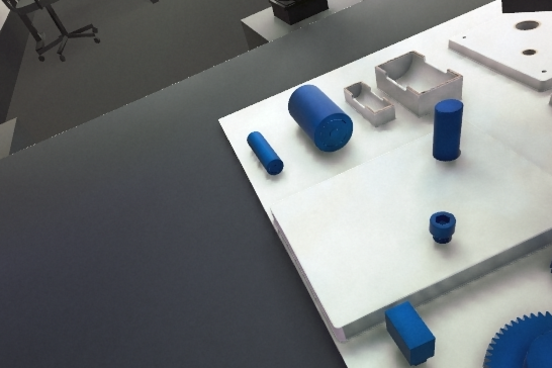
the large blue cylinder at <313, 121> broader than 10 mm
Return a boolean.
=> True
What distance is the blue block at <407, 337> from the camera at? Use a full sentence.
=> The camera is separated from the blue block at <407, 337> by 171 mm.
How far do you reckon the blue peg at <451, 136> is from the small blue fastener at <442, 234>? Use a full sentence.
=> The estimated distance from the small blue fastener at <442, 234> to the blue peg at <451, 136> is 73 mm.
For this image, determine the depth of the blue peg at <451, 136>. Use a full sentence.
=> From the lens, the blue peg at <451, 136> is about 242 mm away.
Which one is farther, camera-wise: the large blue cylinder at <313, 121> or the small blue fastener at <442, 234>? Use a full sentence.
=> Measured from the camera, the farther of the large blue cylinder at <313, 121> and the small blue fastener at <442, 234> is the large blue cylinder.
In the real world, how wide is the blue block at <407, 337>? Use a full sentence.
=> The true width of the blue block at <407, 337> is 27 mm.
